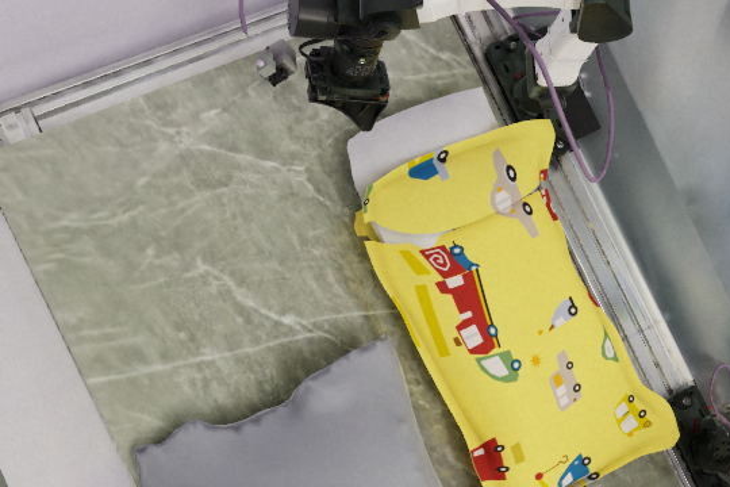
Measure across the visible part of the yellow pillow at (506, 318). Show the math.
Physical size ≈ 25.8 cm
Edges: (420, 355), (585, 286)
Size in the image = √((585 - 420)² + (355 - 286)²) = 179 px
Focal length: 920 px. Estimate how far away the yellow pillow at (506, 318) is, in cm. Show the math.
Depth = focal length × physical size / size in the image = 920 × 25.8 / 179 = 132.6 cm
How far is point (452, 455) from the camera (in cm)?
132.1
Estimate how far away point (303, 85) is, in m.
1.34
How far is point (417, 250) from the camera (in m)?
1.26
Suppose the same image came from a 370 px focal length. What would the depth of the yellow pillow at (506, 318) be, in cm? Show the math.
Depth = focal length × physical size / size in the image = 370 × 25.8 / 179 = 53.3 cm
